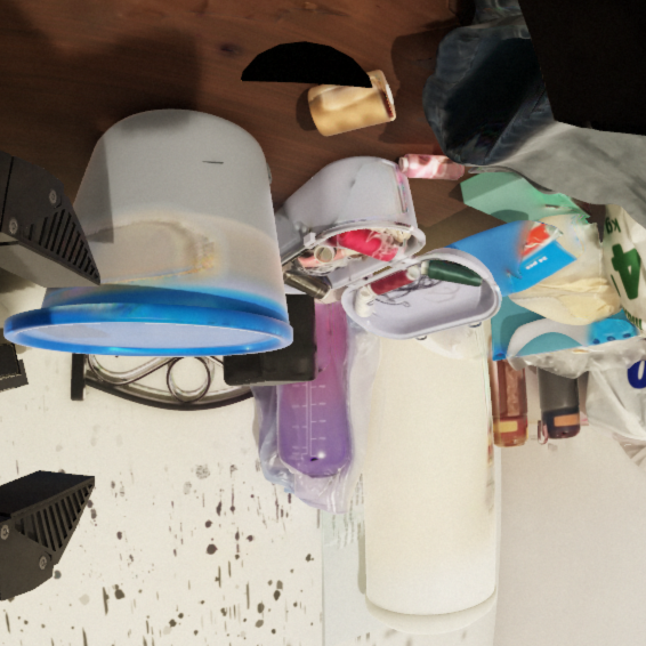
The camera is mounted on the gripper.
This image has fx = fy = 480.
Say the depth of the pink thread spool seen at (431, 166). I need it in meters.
0.36
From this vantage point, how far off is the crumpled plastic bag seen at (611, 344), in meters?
0.57
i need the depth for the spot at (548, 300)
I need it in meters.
0.49
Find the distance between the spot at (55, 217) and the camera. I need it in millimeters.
141
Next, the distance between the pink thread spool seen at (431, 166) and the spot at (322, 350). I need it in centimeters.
31
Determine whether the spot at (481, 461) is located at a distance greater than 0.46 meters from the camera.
Yes
